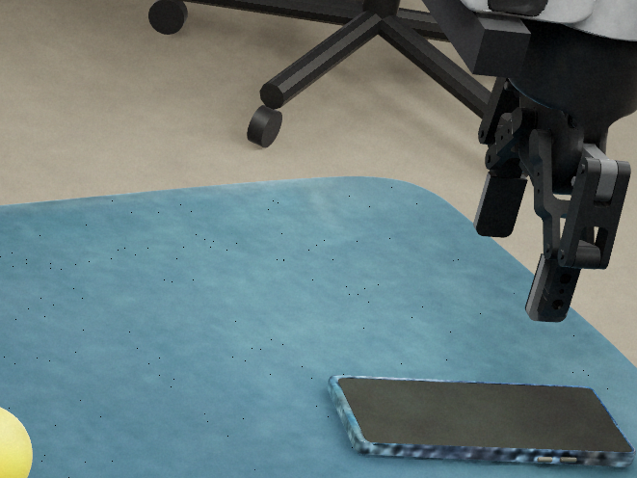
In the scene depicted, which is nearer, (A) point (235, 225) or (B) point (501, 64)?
(B) point (501, 64)

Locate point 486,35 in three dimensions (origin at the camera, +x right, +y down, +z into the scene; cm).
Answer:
(8.3, -10.1, 117.8)

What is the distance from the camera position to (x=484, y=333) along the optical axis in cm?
145.6

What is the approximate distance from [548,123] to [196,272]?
0.925 ft

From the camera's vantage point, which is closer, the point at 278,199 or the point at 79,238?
the point at 79,238

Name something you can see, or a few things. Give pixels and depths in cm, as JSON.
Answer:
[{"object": "smartphone", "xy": [571, 416], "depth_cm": 137.1}]

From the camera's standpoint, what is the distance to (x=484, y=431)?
1336 mm

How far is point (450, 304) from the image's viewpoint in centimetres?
148.0

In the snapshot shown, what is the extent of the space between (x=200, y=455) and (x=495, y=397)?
0.646 ft

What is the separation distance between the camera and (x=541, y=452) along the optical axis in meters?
1.33

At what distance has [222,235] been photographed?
1493 mm

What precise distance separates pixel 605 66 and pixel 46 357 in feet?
1.15

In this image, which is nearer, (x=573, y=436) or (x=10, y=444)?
(x=10, y=444)

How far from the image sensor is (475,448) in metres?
1.32

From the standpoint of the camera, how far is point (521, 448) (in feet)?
4.35

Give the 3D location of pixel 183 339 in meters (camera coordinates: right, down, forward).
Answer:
(-0.078, 0.058, 1.370)

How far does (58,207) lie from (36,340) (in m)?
0.16

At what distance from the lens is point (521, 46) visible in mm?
1186
